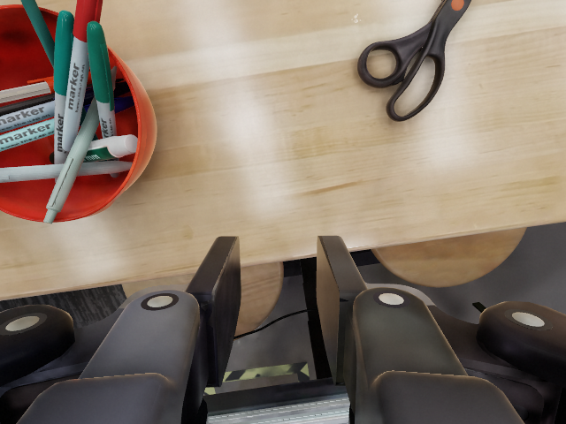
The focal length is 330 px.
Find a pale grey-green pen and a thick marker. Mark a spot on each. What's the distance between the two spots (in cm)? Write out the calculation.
Pale grey-green pen: at (84, 137), depth ≈ 24.5 cm
Thick marker: at (97, 152), depth ≈ 24.7 cm
Offset across the image ≈ 1.4 cm
Depth offset = 24.7 − 24.5 = 0.2 cm
Distance = √(offset across the image² + depth offset²) = √(1.4² + 0.2²) = 1.4 cm
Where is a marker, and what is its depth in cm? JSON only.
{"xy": [60, 103], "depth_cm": 23.1}
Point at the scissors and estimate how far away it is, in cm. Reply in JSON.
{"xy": [447, 13], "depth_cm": 26.9}
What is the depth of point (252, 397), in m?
0.437
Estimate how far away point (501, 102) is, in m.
0.300
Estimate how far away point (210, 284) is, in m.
0.066
